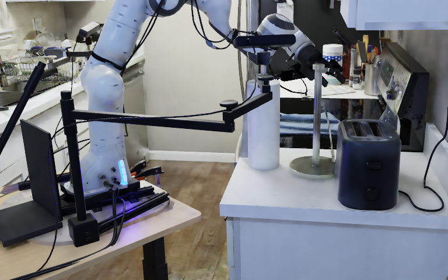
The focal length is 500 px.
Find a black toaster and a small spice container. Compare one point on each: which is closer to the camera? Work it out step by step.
Black toaster: pixel (372, 174), depth ≈ 129.5 cm
Small spice container: pixel (356, 80), depth ≈ 262.7 cm
Depths: 129.5 < 262.7
Closer to the camera: black toaster
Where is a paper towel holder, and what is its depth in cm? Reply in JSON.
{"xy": [321, 167], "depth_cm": 158.7}
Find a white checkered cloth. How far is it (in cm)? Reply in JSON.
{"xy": [328, 91], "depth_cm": 259.2}
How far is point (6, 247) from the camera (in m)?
1.389
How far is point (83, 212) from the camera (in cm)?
137.9
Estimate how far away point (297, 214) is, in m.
1.364
